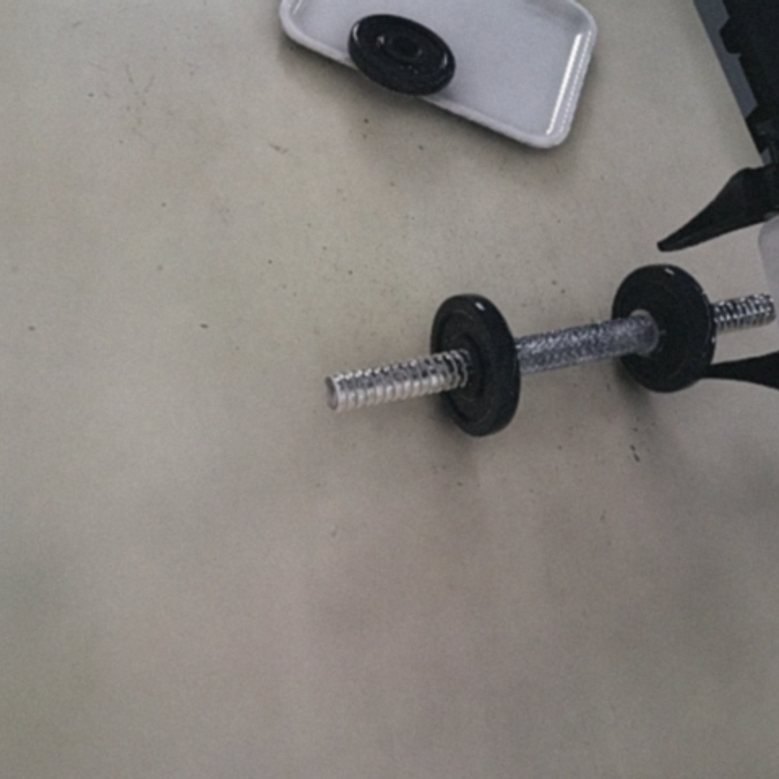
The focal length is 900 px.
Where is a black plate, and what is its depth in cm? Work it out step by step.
Location: (426, 75)
Endpoints: (349, 34), (453, 76)
Size in the image = √((453 - 349)² + (76 - 34)²) = 112 px
Physical size ≈ 9.1 cm
Depth = focal length · physical size / size in the image = 900 · 9.1 / 112 = 73.1 cm
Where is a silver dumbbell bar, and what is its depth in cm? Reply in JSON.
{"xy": [549, 352], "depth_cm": 59.7}
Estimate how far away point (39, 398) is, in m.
0.563
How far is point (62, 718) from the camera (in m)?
0.485
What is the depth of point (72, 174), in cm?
64.4
